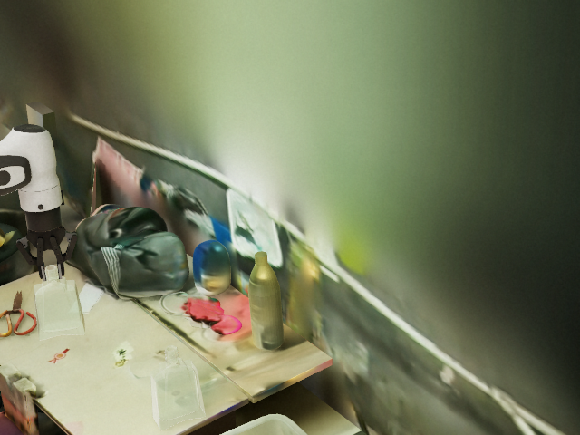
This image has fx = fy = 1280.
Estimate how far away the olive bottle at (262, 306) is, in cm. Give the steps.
Real span ~ 7.1 cm
Opposite edges: (250, 308), (281, 305)
Apparent span = sqrt((281 - 250)**2 + (308 - 305)**2) = 31 px
Depth = focal length * real span / apparent span = 1280 * 7.1 / 31 = 293.2 cm
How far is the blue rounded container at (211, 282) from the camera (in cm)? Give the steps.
Real span ~ 13.8 cm
Opposite edges: (209, 240), (213, 296)
Apparent span = sqrt((213 - 209)**2 + (296 - 240)**2) = 56 px
Depth = focal length * real span / apparent span = 1280 * 13.8 / 56 = 315.4 cm
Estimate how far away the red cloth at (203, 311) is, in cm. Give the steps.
Real span ~ 9.3 cm
Opposite edges: (184, 311), (223, 311)
Apparent span = 223 - 184 = 39 px
Depth = focal length * real span / apparent span = 1280 * 9.3 / 39 = 305.2 cm
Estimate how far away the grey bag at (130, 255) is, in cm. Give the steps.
Real span ~ 23.6 cm
Opposite edges: (108, 290), (157, 213)
Apparent span = sqrt((157 - 108)**2 + (290 - 213)**2) = 91 px
Depth = focal length * real span / apparent span = 1280 * 23.6 / 91 = 332.0 cm
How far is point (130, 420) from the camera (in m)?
2.72
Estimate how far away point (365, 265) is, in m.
2.68
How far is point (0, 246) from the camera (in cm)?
331.7
